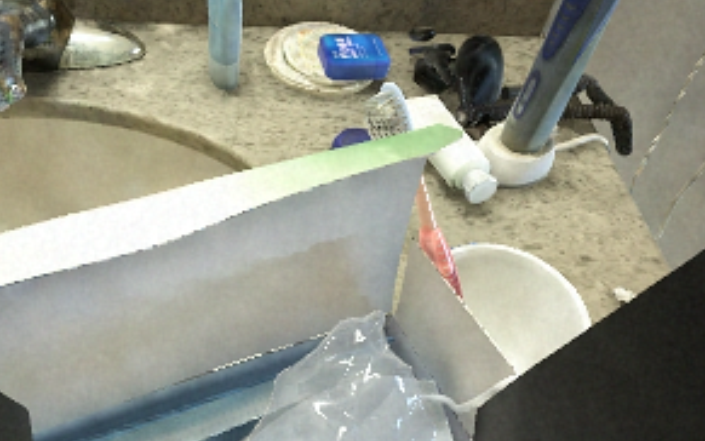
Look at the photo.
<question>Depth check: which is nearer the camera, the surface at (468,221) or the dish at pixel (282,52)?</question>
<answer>The surface at (468,221), I think.</answer>
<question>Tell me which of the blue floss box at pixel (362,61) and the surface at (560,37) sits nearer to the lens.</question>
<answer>Should be the surface at (560,37).</answer>
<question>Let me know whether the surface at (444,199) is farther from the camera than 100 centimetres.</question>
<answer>Nope.</answer>
